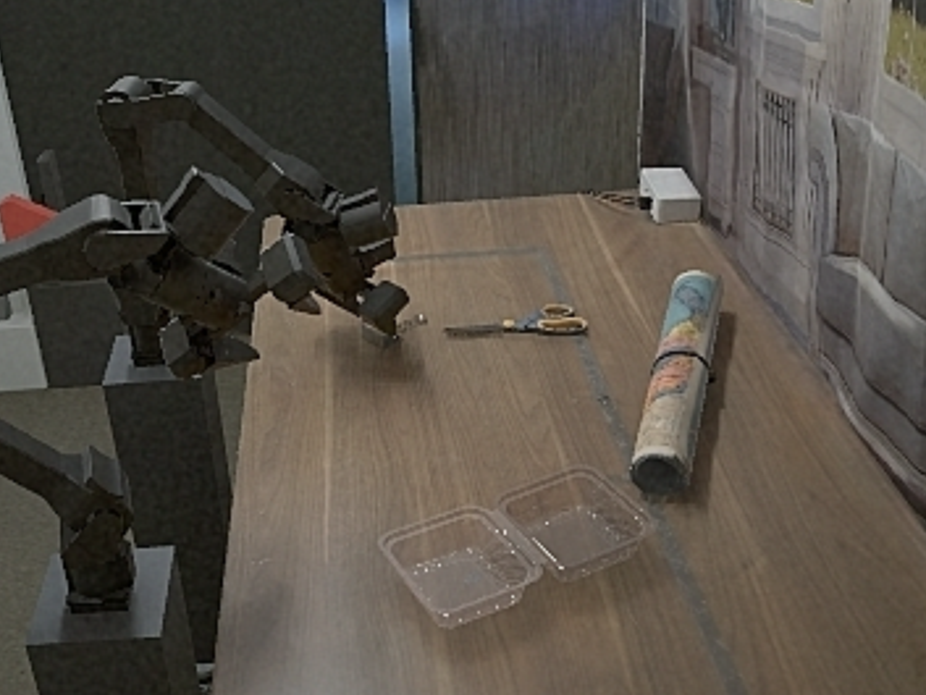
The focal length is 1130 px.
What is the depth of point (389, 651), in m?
1.103
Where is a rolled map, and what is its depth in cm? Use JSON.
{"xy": [672, 415], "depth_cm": 130.3}
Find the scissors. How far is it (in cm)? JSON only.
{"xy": [544, 323], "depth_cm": 161.3}
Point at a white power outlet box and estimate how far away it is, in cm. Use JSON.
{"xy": [683, 198], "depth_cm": 186.3}
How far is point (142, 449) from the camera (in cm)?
165.0
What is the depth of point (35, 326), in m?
3.178
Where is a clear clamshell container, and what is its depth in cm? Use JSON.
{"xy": [583, 520], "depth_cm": 124.2}
